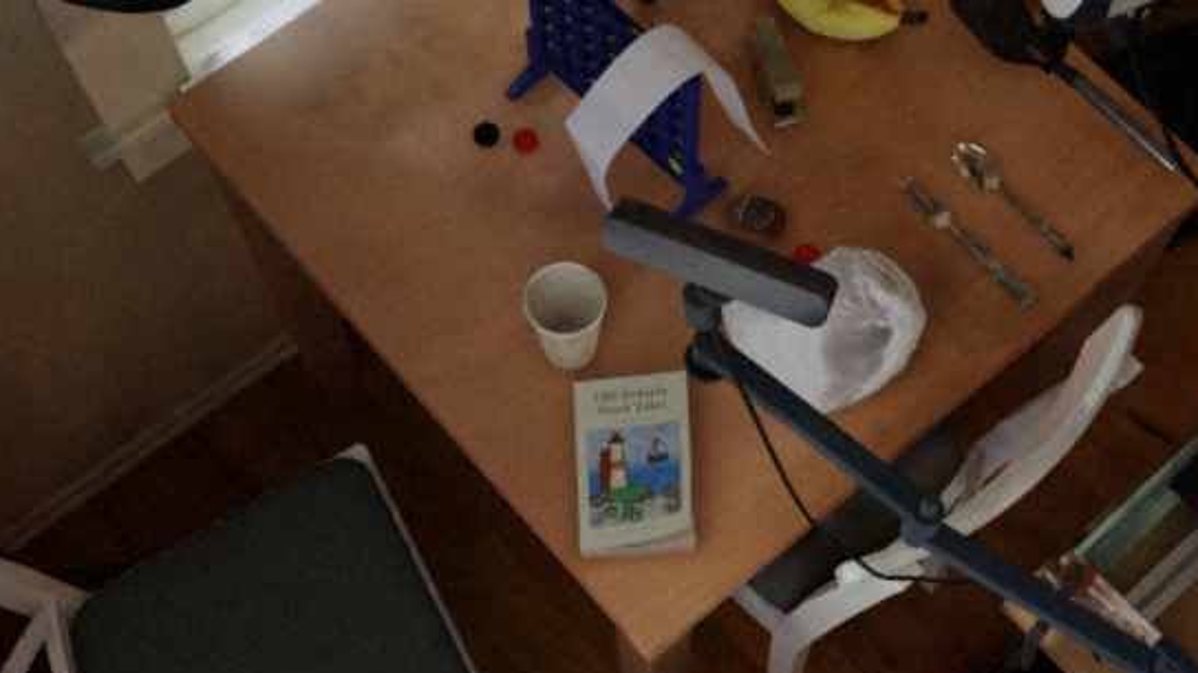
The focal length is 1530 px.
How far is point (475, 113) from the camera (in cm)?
184.0
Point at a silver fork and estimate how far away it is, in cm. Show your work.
Pixel: (940, 219)
Endpoints: (902, 182), (1030, 302)
Size in pixels = sqrt((1030 - 902)^2 + (302 - 182)^2) = 175 px
Real size ≈ 20.9 cm
Depth = focal length * real size / size in pixels = 1530 * 20.9 / 175 = 182.7 cm
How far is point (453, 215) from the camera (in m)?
1.793
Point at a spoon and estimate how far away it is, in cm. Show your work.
Pixel: (965, 153)
Endpoints: (957, 145), (1072, 260)
Size in pixels = sqrt((1072 - 957)^2 + (260 - 145)^2) = 163 px
Real size ≈ 19.5 cm
Depth = focal length * real size / size in pixels = 1530 * 19.5 / 163 = 183.0 cm
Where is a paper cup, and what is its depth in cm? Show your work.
Pixel: (563, 307)
Endpoints: (564, 263), (564, 368)
Size in pixels = 368 - 263 = 105 px
Real size ≈ 12.1 cm
Depth = focal length * real size / size in pixels = 1530 * 12.1 / 105 = 176.3 cm
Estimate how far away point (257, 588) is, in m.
1.893
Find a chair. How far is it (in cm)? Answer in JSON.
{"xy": [226, 638], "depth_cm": 187.1}
